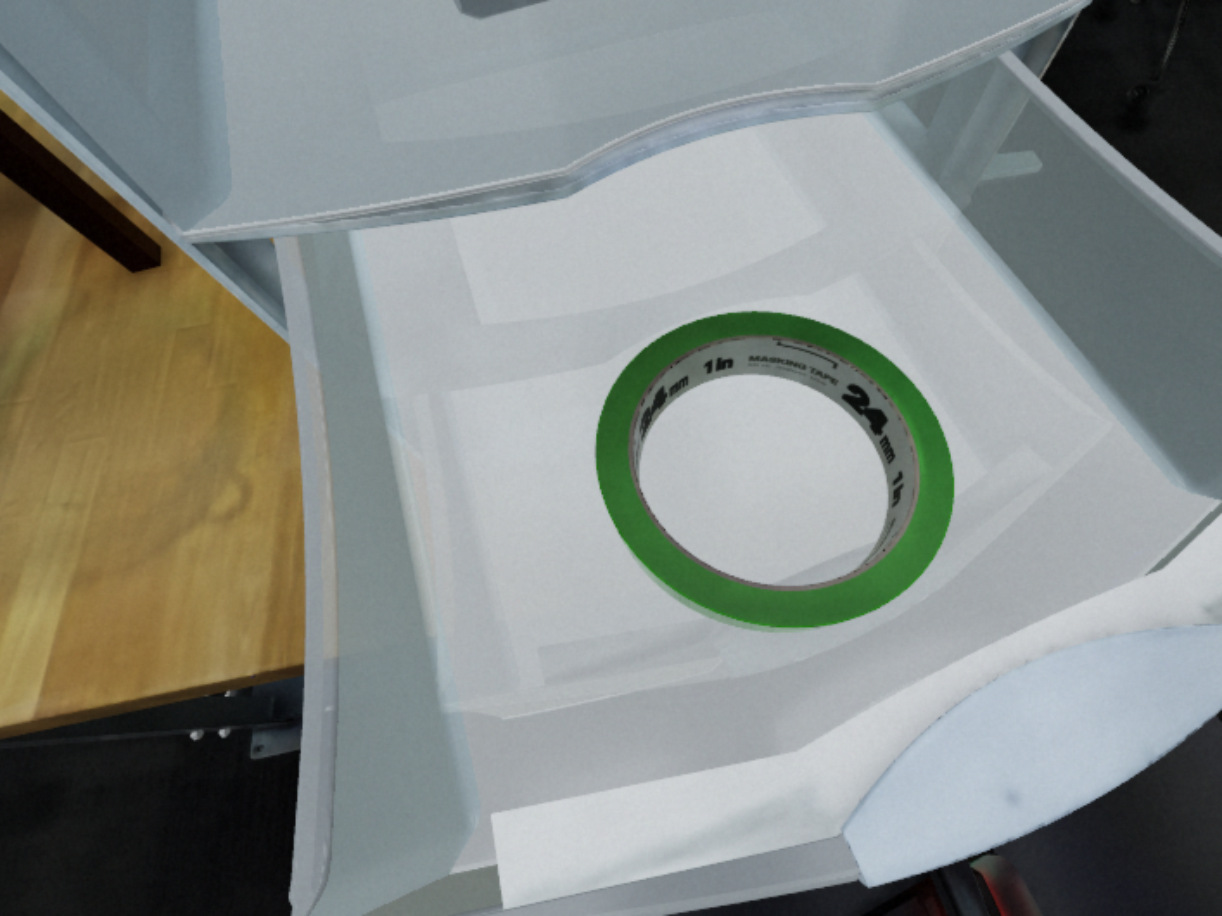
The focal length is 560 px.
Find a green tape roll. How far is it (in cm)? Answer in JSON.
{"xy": [770, 332], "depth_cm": 17.8}
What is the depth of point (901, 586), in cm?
14.6
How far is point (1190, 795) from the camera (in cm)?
26.6
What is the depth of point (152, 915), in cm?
80.7
